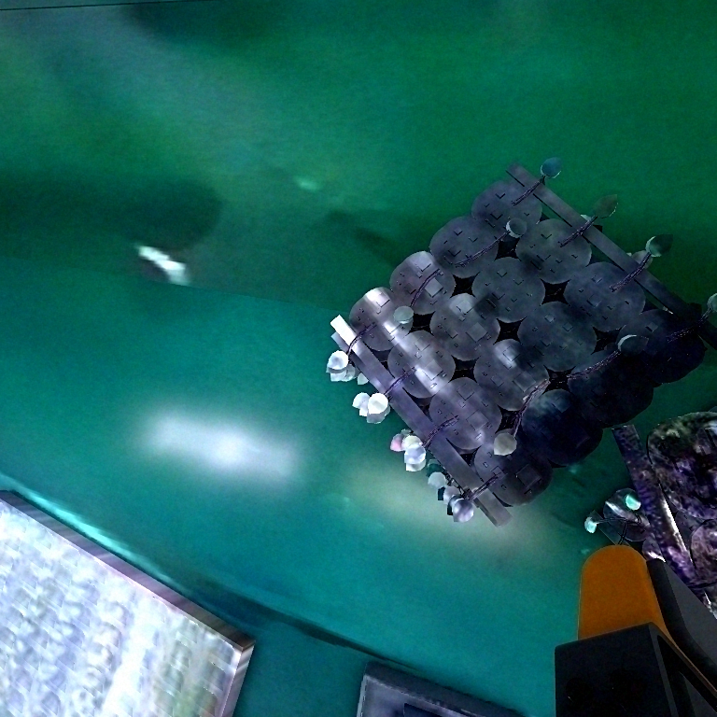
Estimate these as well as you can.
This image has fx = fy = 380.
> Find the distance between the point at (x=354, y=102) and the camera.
30.0 cm
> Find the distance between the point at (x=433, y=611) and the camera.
22.8 cm
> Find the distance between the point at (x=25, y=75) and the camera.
38.7 cm
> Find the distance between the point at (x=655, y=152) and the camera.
24.6 cm
